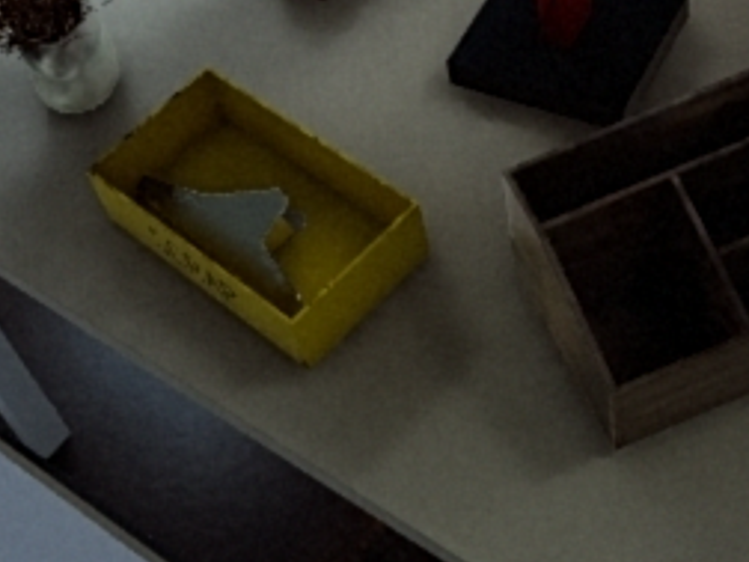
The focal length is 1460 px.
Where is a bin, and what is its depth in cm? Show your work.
Pixel: (206, 126)
Endpoints: (202, 284), (315, 136)
Size in pixels = √((315 - 202)² + (284 - 136)²) = 186 px
Actual size ≈ 14.0 cm
Depth = focal length · actual size / size in pixels = 1460 · 14.0 / 186 = 109.9 cm
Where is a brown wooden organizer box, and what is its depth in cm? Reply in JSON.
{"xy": [732, 272], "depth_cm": 94.9}
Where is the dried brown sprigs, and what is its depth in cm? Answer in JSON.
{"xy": [75, 63], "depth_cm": 118.6}
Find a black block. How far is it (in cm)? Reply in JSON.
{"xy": [569, 37], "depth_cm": 112.9}
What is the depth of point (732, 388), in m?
0.960
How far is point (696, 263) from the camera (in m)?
0.961
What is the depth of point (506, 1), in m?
1.179
